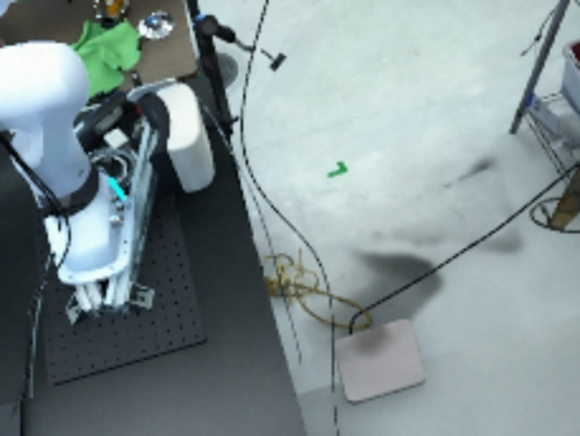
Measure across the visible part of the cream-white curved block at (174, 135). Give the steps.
True size ≈ 21.8 cm
Opposite edges: (156, 83), (193, 189)
Size in pixels = √((193 - 156)² + (189 - 83)²) = 112 px
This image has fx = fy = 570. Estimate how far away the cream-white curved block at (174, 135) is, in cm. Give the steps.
Distance = focal length × true size / size in pixels = 570 × 21.8 / 112 = 110.9 cm
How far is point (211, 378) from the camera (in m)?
1.011
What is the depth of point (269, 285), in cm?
185.3
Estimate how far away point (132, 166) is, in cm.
119.8
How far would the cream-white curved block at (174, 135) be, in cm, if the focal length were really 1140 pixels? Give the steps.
Distance = focal length × true size / size in pixels = 1140 × 21.8 / 112 = 221.9 cm
